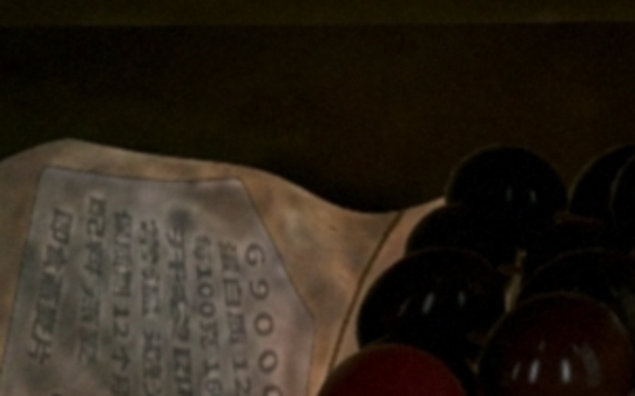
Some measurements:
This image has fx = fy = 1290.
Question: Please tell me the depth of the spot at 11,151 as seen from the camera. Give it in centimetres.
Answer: 30.7 centimetres

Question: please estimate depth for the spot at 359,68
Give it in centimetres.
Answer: 29.5 centimetres

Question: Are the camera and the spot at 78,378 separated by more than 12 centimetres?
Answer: Yes

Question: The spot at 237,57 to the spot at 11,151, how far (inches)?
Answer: 2.3 inches

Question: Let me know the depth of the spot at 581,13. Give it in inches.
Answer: 8.1 inches

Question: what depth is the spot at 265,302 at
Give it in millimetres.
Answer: 261 millimetres

